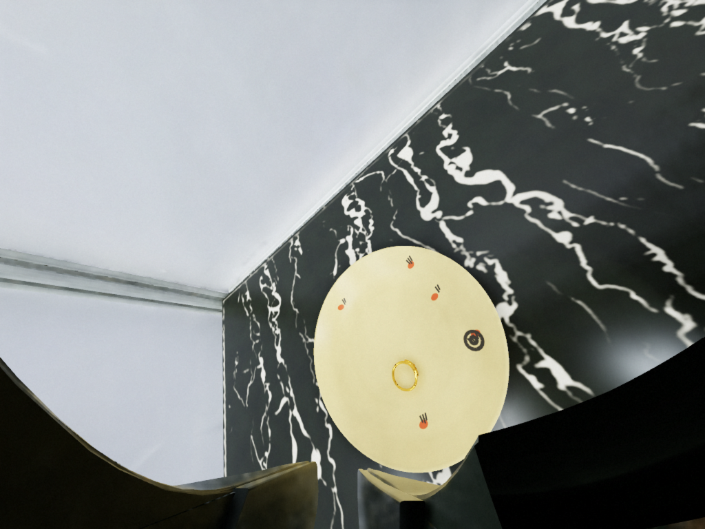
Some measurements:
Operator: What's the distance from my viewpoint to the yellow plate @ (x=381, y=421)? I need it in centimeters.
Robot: 16.9
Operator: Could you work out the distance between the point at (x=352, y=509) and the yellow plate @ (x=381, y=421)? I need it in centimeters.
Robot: 6.9
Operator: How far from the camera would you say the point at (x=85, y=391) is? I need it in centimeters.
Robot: 25.8
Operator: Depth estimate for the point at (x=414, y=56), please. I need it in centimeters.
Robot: 23.1
